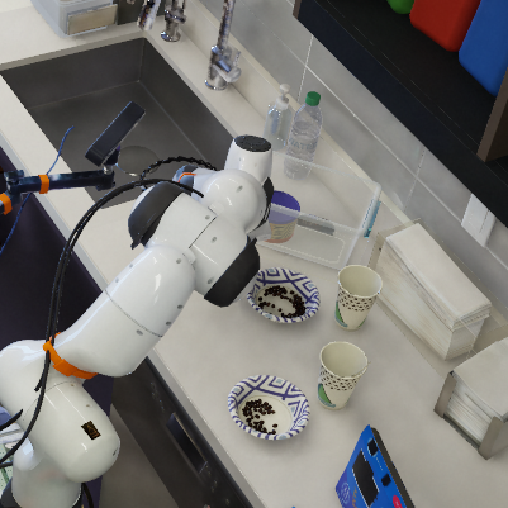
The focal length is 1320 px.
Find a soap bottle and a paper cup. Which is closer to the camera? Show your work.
Soap bottle: pixel (280, 110), depth: about 291.4 cm
Paper cup: pixel (365, 280), depth: about 258.8 cm
Compare the depths: 258.8 < 291.4
Answer: paper cup
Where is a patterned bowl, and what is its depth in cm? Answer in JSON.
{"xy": [295, 281], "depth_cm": 265.1}
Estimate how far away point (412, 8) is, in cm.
217.9
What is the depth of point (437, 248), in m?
2.561
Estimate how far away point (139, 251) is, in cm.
269.6
